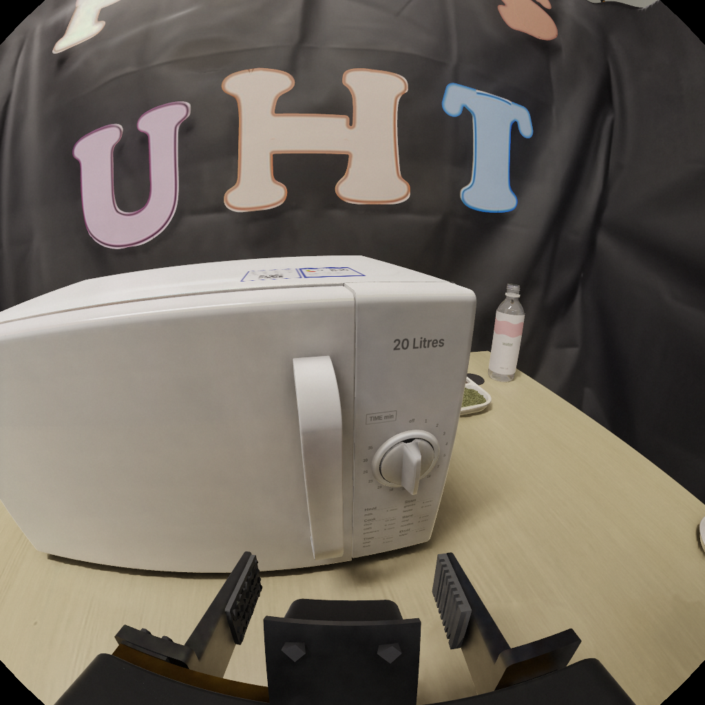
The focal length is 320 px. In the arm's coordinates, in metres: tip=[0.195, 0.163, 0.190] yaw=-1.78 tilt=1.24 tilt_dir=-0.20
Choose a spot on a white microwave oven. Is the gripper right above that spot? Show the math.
White microwave oven: pixel (354, 412)
Going straight down, the gripper lands at: (349, 658)
Gap right in the image ≈ 0.003 m
Gap up in the image ≈ 0.093 m
Image right, in the arm's axes = (cos(yaw), sin(yaw)) = (cos(-1.78), sin(-1.78)) = (-0.208, -0.978)
Image up, in the arm's axes = (-sin(yaw), cos(yaw)) = (0.978, -0.208)
Move = gap right · image right + gap up · image up = 0.003 · (-0.208, -0.978) + 0.093 · (0.978, -0.208) = (0.090, -0.022) m
Target = tip + move = (0.195, 0.163) + (0.090, -0.022) = (0.285, 0.141) m
Distance to move = √(0.090² + (-0.022)²) = 0.093 m
Lined up (within 0.02 m)? 0.093 ≥ 0.02, so no
